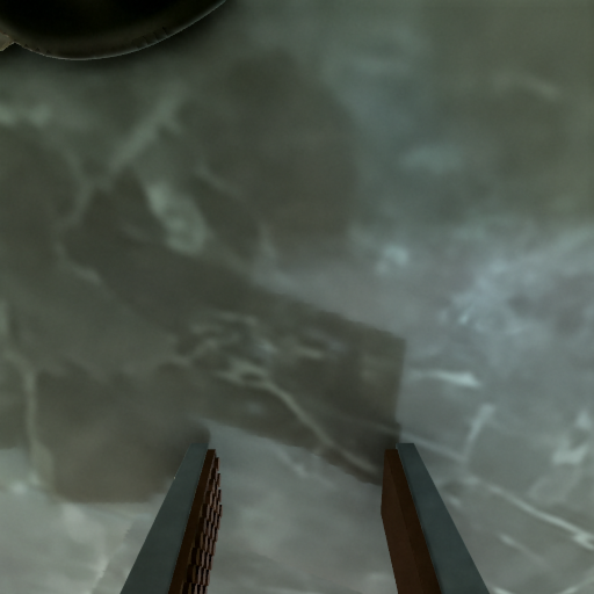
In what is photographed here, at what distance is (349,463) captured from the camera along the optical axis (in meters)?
0.14

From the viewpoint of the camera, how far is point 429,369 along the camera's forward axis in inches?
4.87

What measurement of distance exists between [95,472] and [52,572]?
0.145 feet

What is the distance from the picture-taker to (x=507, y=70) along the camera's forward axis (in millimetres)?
96

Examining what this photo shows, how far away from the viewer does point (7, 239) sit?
0.11 meters

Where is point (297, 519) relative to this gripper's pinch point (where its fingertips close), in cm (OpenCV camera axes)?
(-0.1, 1.7, 1.5)

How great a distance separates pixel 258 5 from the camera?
0.09m

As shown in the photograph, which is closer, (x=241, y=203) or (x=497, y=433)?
(x=241, y=203)

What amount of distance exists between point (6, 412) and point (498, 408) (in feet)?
0.41

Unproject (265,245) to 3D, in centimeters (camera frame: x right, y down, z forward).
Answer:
(-0.7, -1.1, 11.0)

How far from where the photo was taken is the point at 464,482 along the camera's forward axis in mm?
139

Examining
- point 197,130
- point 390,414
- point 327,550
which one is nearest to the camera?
point 197,130

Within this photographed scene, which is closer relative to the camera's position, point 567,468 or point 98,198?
point 98,198

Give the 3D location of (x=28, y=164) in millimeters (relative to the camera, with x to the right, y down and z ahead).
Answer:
(-55, -27, 102)

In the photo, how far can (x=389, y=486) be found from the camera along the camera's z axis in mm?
119

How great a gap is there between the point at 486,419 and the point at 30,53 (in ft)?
0.43

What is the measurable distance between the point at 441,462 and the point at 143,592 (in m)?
0.08

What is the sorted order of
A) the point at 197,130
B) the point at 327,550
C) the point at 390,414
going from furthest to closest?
1. the point at 327,550
2. the point at 390,414
3. the point at 197,130

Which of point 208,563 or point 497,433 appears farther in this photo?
point 497,433

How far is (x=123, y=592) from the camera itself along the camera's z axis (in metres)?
0.09

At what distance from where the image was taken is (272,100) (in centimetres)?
9.8

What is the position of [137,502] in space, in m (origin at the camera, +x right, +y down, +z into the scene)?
(-0.045, 0.058, 0.141)

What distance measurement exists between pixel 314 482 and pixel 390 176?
8.5 cm

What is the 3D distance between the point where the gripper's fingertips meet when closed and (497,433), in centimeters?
5.2

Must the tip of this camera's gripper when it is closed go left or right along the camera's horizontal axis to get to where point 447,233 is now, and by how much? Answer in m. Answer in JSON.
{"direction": "right", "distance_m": 0.031}

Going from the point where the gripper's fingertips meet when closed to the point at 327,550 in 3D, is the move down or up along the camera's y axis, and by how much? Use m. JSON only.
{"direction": "down", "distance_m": 0.029}
